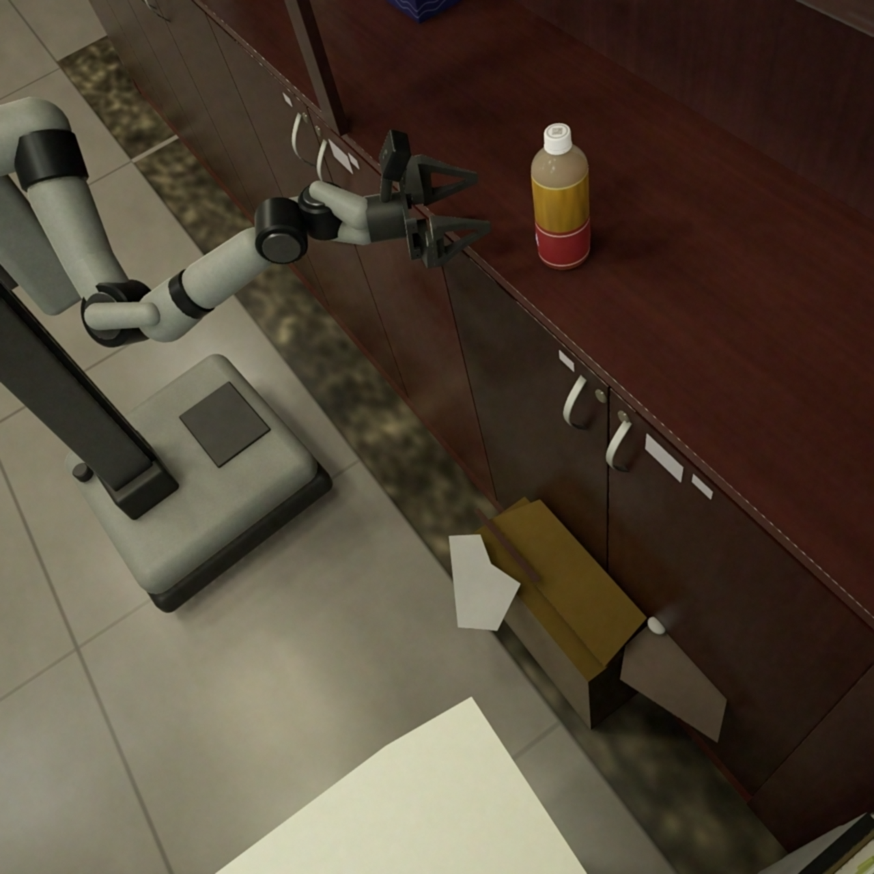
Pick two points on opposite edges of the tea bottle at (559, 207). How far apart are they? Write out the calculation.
True size ≈ 6.4 cm
Edge pixels: (534, 209), (589, 205)
Size in the image = √((589 − 534)² + (209 − 205)²) = 55 px
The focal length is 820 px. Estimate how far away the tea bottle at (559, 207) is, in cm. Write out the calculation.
Depth = focal length × true size / size in the image = 820 × 6.4 / 55 = 95.4 cm
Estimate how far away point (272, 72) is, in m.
1.42
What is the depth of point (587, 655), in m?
1.38
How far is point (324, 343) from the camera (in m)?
2.31
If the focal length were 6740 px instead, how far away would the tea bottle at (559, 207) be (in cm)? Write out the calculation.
Depth = focal length × true size / size in the image = 6740 × 6.4 / 55 = 784.3 cm
